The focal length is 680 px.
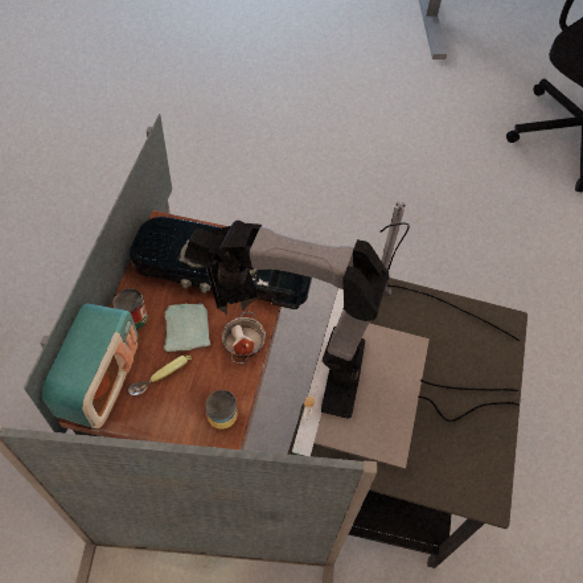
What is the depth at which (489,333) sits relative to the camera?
166.0 centimetres

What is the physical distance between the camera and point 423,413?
5.082 ft

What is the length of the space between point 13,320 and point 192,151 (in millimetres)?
987

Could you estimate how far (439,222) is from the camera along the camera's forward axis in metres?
2.73

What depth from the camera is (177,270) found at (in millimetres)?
1660

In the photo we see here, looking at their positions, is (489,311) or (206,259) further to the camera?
(489,311)

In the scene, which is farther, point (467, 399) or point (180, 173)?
point (180, 173)

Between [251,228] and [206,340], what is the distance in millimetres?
435

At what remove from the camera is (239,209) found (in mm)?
2722

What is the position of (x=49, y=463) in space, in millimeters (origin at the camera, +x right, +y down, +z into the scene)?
(-480, 339, 1405)

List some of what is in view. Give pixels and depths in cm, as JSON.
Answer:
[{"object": "light teal cloth", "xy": [180, 336], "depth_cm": 160.7}, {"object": "silver metal pot", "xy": [247, 323], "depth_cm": 162.7}]

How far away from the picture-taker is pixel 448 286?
2.57m

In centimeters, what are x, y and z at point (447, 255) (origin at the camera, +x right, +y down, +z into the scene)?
(60.9, -14.0, 264.5)

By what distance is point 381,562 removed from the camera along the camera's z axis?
206.4 cm

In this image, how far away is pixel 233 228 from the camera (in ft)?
4.13

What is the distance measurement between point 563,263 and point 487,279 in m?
0.33

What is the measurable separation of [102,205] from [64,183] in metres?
0.20

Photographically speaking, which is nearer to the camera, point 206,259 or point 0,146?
point 206,259
